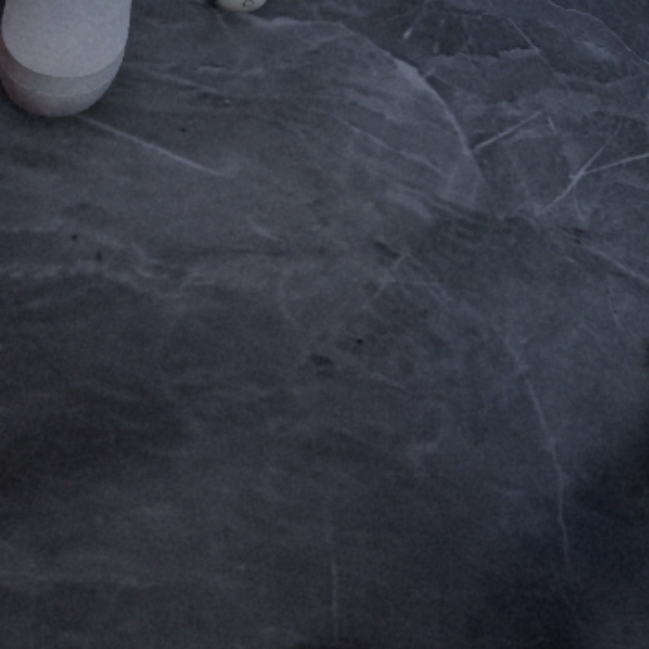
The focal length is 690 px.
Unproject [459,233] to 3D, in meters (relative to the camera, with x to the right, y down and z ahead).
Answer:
(0.051, -0.035, 0.258)

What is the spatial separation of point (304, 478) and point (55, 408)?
0.073m

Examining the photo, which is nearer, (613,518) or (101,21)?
(101,21)

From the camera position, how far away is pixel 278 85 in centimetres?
24.5

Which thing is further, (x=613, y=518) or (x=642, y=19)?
(x=642, y=19)

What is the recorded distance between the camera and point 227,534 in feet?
0.589

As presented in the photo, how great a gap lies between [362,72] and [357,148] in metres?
0.041

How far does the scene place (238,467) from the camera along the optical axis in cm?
18.8

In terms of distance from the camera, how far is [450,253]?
9.93 inches

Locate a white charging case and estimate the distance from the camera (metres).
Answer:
(68, 30), 0.181 metres

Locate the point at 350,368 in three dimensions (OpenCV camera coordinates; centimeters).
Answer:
(0.8, 1.4, 21.5)

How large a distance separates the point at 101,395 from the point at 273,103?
12.2cm

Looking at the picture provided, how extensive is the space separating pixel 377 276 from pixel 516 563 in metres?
0.109

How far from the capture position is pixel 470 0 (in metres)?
0.324

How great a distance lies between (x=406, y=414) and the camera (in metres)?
0.218

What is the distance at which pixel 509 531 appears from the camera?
0.716 ft

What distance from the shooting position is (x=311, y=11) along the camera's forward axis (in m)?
0.267
